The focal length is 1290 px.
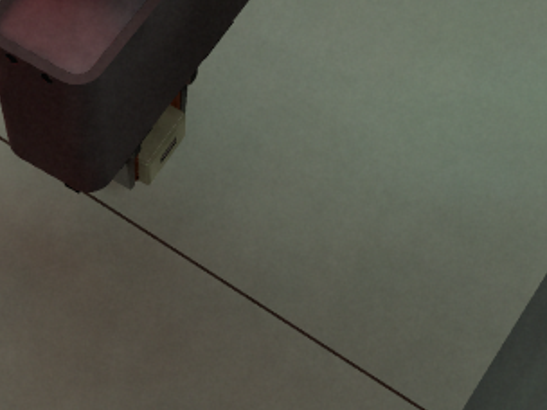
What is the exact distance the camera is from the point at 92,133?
48.6 centimetres

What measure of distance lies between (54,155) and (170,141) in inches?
4.39

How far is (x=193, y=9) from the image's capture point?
20.11 inches

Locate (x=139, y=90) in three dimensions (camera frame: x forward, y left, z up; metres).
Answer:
(0.502, 0.051, 0.044)

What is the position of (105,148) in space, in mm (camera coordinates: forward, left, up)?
(501, 64, 22)

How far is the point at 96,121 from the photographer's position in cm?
47.9

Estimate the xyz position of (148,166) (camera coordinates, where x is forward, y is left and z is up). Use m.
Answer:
(0.604, 0.058, 0.018)

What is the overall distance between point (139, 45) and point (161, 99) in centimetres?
5.9

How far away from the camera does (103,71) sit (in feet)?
1.497

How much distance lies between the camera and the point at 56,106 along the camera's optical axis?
18.60 inches

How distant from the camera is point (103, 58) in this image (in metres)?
0.459

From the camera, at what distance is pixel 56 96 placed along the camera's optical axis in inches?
18.31

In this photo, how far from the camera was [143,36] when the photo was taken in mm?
475

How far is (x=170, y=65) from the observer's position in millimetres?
520
